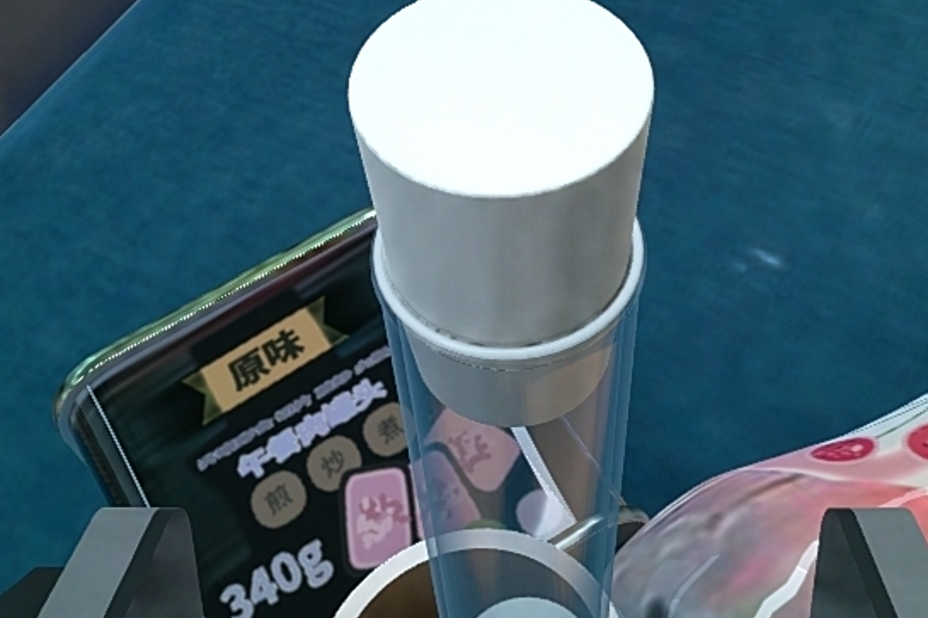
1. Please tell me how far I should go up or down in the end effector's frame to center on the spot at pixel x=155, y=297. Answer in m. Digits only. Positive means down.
0.073
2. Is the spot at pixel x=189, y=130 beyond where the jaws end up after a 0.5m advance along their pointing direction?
nope
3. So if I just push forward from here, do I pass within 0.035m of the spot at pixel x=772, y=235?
nope
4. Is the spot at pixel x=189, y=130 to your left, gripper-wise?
yep
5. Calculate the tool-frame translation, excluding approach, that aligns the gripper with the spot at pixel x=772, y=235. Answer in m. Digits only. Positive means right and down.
[0.066, 0.054]
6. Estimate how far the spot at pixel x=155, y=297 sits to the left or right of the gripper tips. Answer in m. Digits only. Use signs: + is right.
-0.101
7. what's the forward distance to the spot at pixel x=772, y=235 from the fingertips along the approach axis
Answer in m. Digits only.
0.216
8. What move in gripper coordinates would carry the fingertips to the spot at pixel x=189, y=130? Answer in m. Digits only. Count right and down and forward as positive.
[-0.101, 0.043, 0.270]
